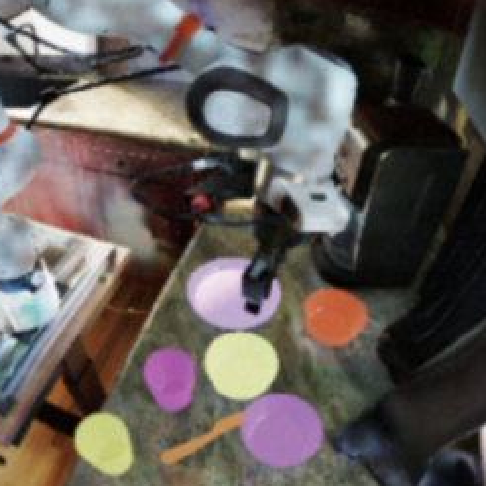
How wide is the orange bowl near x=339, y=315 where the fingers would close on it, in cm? about 11.8 cm
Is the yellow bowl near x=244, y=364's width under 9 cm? no
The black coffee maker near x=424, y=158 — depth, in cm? about 64.3 cm
